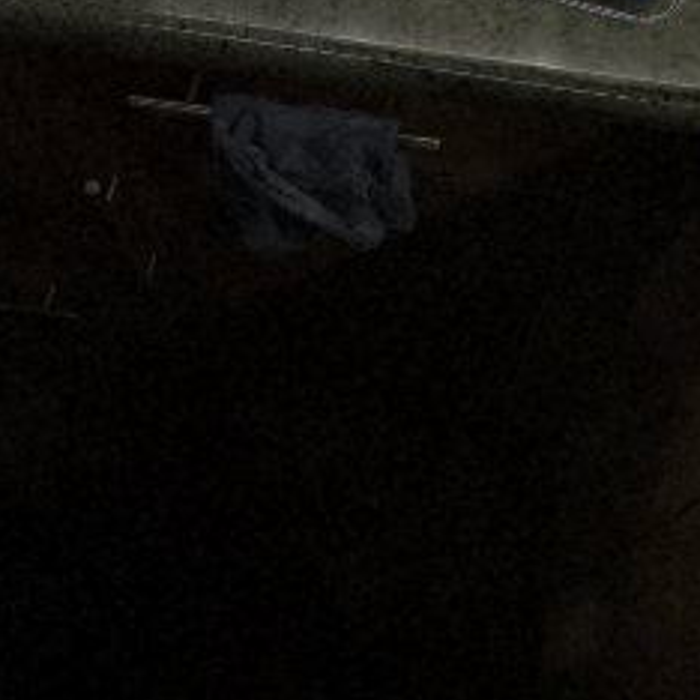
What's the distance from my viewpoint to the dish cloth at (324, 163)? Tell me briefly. 0.602 meters, roughly.
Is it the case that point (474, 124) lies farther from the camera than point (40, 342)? No
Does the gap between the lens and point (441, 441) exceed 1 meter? Yes
